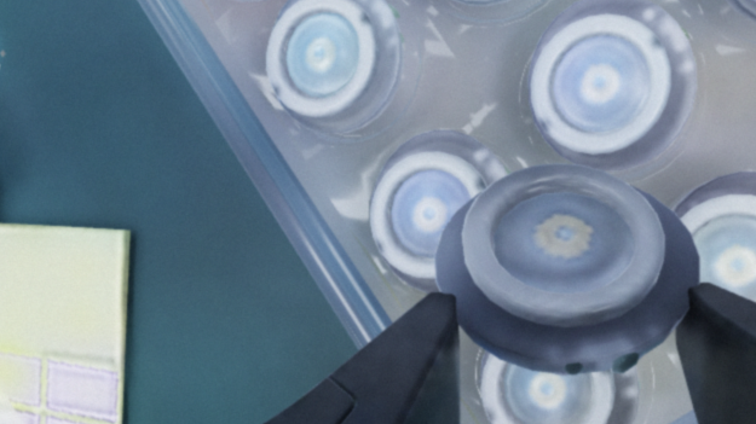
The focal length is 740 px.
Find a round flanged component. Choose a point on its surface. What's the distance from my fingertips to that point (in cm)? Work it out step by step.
Where the fingertips would meet: pixel (558, 321), depth ≈ 11.3 cm
Round flanged component: pixel (601, 239), depth ≈ 11.0 cm
Ahead = object depth - fingertip depth = 11.0 - 11.3 = -0.3 cm
Right of the fingertips ≈ 0.6 cm
Down from the fingertips ≈ -1.2 cm
Straight-line distance = sqrt(ahead^2 + right^2 + down^2) = sqrt((-0.3)^2 + 0.6^2 + (-1.2)^2) = 1.4 cm
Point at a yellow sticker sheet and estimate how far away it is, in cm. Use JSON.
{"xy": [27, 308], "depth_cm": 26.7}
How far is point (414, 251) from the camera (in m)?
0.178
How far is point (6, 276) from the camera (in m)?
0.270
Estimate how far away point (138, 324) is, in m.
0.255
